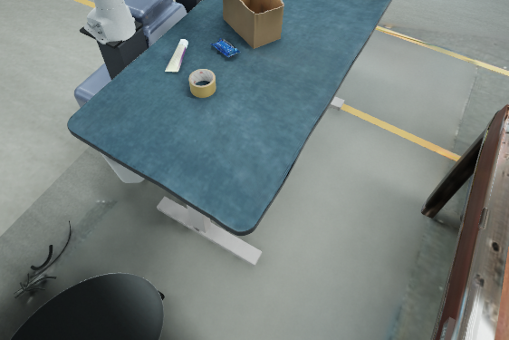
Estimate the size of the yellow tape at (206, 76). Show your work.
Real size ≈ 8.7 cm
Opposite edges: (189, 83), (215, 83)
Apparent size = 215 − 189 = 26 px
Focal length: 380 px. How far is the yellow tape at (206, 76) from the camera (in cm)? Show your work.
Distance = focal length × real size ÷ apparent size = 380 × 8.7 ÷ 26 = 127.2 cm
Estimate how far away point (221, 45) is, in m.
1.420
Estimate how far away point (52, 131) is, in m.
2.205
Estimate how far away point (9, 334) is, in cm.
154.0
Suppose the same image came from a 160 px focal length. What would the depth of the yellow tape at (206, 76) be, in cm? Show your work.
Distance = focal length × real size ÷ apparent size = 160 × 8.7 ÷ 26 = 53.5 cm
